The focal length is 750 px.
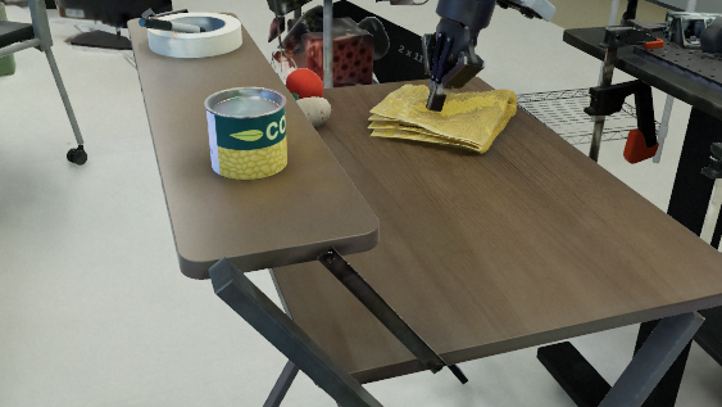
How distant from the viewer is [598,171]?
92.9 cm

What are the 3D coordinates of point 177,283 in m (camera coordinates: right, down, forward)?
(-0.472, 0.205, 1.932)

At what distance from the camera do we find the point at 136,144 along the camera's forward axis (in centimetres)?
268.6

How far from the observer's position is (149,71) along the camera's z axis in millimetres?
837

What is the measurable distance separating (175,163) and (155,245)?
1.52 metres

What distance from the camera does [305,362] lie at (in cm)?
53.2

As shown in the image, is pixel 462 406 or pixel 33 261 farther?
pixel 33 261

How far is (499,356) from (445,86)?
0.88m

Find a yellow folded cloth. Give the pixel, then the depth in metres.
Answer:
(464,125), 1.006 metres

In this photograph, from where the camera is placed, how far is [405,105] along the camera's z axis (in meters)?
1.06

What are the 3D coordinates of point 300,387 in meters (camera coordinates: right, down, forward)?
(-0.128, 0.392, 1.599)

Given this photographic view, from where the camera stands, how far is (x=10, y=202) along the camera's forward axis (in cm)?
229.5

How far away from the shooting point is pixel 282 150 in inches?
24.34

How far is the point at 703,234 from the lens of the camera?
97.9 centimetres

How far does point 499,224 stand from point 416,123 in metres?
0.24

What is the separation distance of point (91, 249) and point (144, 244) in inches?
5.47

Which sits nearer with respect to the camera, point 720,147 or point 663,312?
point 663,312
